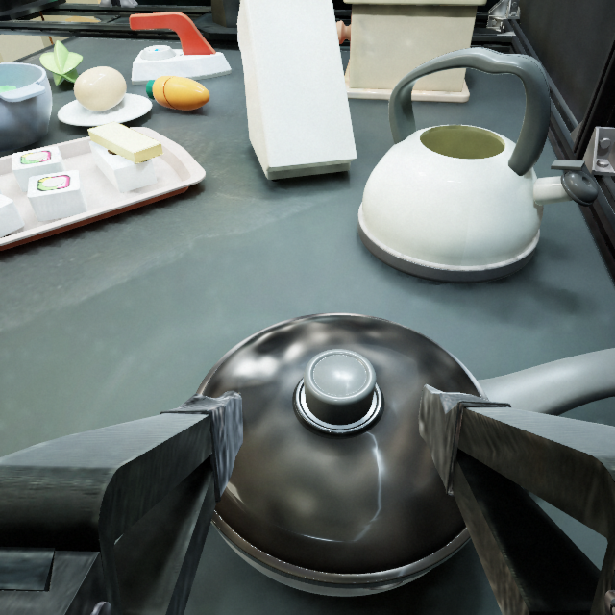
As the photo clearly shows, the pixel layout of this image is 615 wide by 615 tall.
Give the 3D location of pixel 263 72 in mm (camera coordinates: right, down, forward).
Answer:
(-34, -184, 376)

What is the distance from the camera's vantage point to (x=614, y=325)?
0.912ft

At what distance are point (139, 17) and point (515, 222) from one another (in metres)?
0.561

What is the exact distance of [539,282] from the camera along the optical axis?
0.309 meters

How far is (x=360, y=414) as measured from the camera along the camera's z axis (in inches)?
6.74

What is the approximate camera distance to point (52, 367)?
10.17 inches

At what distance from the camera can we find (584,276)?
1.027ft

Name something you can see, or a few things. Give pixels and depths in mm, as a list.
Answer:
- white sushi slice (66, 194): 363 mm
- white kettle (459, 227): 286 mm
- green fruit (66, 70): 597 mm
- carrot (191, 99): 528 mm
- knife block (309, 58): 383 mm

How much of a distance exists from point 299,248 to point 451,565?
220 mm

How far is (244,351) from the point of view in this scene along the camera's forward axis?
206 millimetres

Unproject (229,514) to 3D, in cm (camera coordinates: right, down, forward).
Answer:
(-2.5, 6.7, 15.6)

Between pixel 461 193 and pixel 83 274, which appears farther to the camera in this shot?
pixel 83 274

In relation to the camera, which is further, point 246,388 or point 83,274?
point 83,274

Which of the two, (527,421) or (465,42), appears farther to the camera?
(465,42)

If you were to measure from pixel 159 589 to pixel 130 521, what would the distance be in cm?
2.8

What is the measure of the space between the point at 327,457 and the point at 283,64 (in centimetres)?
32.5

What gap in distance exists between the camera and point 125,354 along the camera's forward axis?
0.870 feet

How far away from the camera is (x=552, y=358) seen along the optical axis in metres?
0.259
